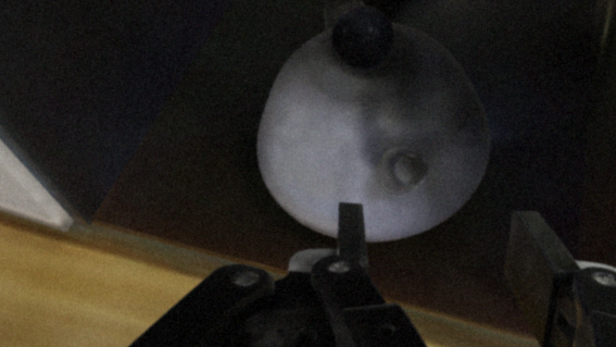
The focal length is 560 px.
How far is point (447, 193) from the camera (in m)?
0.282
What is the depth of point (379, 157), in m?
0.264
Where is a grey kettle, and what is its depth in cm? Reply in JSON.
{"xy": [385, 155], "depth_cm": 26.1}
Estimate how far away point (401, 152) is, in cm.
24.5
